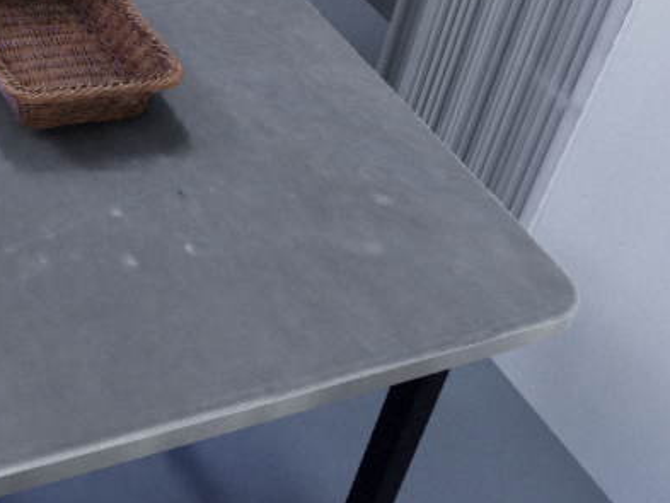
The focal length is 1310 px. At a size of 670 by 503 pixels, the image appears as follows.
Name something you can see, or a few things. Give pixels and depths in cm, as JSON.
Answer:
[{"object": "brown wicker basket", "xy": [92, 104], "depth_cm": 132.3}]

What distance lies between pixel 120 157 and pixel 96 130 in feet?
0.16

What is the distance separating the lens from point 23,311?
3.658 feet

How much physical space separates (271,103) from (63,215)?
12.74 inches

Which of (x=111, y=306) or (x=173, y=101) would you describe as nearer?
(x=111, y=306)

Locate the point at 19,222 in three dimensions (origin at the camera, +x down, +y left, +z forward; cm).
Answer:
(-2.7, 29.3, 120.1)

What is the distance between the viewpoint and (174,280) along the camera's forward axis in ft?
3.91

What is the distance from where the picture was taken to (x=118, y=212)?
1.25 meters

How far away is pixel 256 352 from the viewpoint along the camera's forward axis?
1148mm

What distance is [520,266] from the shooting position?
4.376 ft

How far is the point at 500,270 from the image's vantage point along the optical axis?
132.1 cm

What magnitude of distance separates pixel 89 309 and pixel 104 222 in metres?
0.12

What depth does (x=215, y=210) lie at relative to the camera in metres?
1.28

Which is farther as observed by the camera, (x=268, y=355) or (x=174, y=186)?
(x=174, y=186)

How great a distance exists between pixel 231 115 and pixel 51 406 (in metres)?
0.48

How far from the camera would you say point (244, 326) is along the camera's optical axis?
116.9cm

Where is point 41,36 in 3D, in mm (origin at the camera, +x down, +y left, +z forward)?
(-241, 328, 1446)

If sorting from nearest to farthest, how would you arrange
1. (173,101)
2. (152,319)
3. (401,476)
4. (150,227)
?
(152,319) → (150,227) → (173,101) → (401,476)
